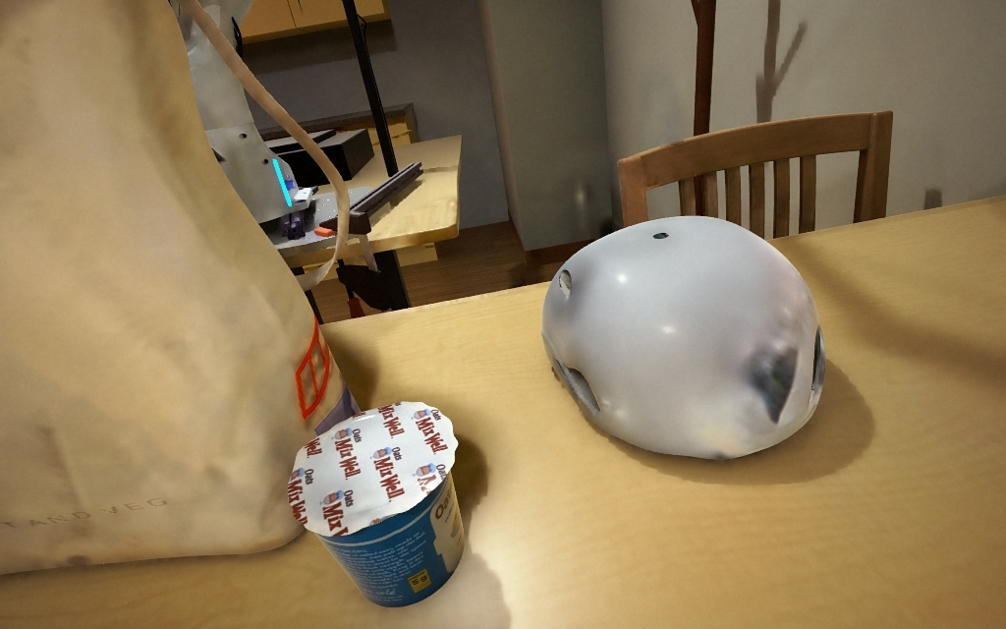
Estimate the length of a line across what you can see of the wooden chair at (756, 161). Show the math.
Real size ~ 16.3 cm
Opposite edges: (752, 123), (764, 217)
Size in the image = sqrt((764 - 752)**2 + (217 - 123)**2) = 95 px
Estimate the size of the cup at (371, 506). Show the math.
Real size ~ 9.0 cm
Opposite edges: (292, 512), (457, 500)
Size in the image = sqrt((457 - 292)**2 + (512 - 500)**2) = 165 px
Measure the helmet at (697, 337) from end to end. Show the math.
Real size ~ 20.3 cm
Opposite edges: (556, 373), (816, 308)
Size in the image = sqrt((816 - 556)**2 + (373 - 308)**2) = 268 px
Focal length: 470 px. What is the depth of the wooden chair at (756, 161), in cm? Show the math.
Depth = focal length * real size / size in the image = 470 * 16.3 / 95 = 80.6 cm
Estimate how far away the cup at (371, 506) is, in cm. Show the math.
Depth = focal length * real size / size in the image = 470 * 9.0 / 165 = 25.6 cm
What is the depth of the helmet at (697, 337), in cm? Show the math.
Depth = focal length * real size / size in the image = 470 * 20.3 / 268 = 35.6 cm
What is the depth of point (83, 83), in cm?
22.2
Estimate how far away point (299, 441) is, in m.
0.334
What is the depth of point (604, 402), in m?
0.354
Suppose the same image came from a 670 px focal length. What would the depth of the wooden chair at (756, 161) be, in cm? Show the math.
Depth = focal length * real size / size in the image = 670 * 16.3 / 95 = 115.0 cm
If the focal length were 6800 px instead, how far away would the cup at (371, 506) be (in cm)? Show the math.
Depth = focal length * real size / size in the image = 6800 * 9.0 / 165 = 370.9 cm
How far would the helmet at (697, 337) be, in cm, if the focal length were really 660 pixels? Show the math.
Depth = focal length * real size / size in the image = 660 * 20.3 / 268 = 50.0 cm
